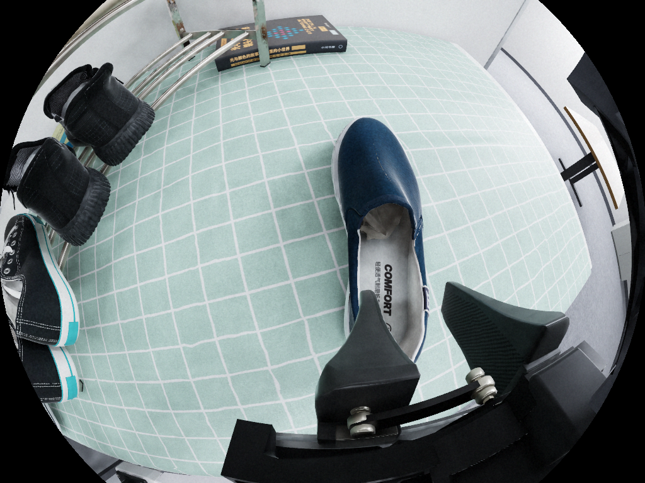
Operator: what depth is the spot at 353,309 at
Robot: 15.2cm
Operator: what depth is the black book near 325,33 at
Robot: 31.1cm
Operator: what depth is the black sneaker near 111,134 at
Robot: 13.1cm
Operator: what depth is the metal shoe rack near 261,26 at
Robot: 22.7cm
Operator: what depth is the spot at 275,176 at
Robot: 24.6cm
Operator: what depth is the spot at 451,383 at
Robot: 19.4cm
